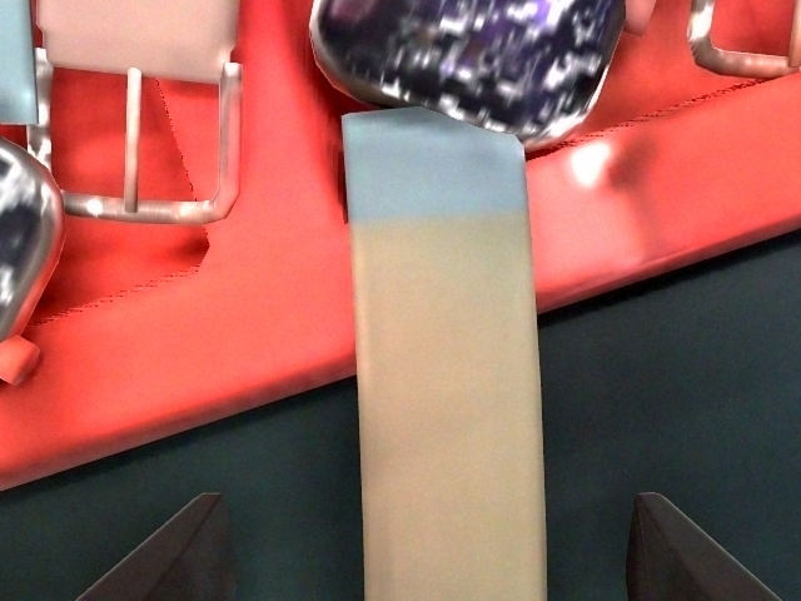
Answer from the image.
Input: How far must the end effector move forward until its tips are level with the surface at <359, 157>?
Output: 1.4 centimetres
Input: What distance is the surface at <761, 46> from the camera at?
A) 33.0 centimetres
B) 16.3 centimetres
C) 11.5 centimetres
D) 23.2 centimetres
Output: C)
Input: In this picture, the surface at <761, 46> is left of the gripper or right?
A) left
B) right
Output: B)
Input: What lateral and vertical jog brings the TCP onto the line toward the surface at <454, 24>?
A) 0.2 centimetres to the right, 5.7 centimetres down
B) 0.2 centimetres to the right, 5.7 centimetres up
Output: B)
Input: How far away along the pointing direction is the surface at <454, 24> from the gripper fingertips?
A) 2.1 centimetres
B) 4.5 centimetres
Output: A)
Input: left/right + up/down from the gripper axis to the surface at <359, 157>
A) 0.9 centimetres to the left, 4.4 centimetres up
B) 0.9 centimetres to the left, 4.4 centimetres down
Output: A)
